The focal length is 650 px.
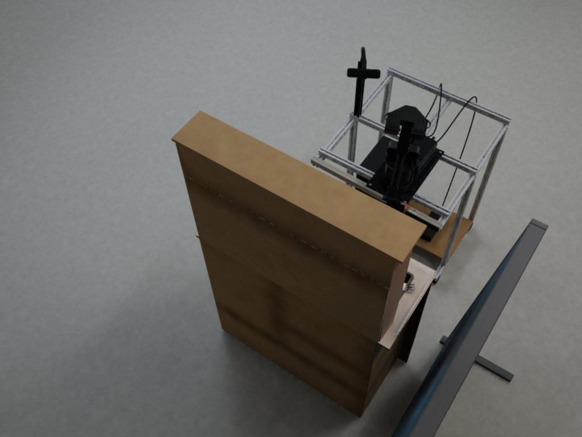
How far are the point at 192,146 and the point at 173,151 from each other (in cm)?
144.4

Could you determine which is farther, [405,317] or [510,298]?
[510,298]

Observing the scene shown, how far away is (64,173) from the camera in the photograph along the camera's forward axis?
114.87 inches

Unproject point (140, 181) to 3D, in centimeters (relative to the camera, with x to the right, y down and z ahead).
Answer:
(-66.8, -16.5, 288.2)

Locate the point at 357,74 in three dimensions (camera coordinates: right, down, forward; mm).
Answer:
(179, -388, 1754)

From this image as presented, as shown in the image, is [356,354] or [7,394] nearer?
[356,354]

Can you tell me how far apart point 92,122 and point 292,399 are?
5.430 ft

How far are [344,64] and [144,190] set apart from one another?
1.208m

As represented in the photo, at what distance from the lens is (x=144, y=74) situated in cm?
327.1

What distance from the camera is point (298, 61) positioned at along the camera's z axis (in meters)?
3.302

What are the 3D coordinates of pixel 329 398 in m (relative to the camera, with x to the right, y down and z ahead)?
(0.136, 0.639, 2.304)

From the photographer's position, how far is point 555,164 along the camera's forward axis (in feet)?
9.474

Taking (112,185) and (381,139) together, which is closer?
(381,139)

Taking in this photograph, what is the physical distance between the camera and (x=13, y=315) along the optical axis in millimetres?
2518

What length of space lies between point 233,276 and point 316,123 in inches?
49.79

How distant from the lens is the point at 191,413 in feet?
7.491

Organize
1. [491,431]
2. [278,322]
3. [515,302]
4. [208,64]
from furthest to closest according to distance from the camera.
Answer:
[208,64]
[515,302]
[491,431]
[278,322]

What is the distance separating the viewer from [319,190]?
1.489 meters

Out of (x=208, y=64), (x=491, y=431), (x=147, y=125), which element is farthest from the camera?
(x=208, y=64)

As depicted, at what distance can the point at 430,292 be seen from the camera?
253.7 cm

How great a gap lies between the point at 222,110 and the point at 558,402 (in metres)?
1.917

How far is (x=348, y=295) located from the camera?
163.2 centimetres

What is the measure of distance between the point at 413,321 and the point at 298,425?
55.5 cm
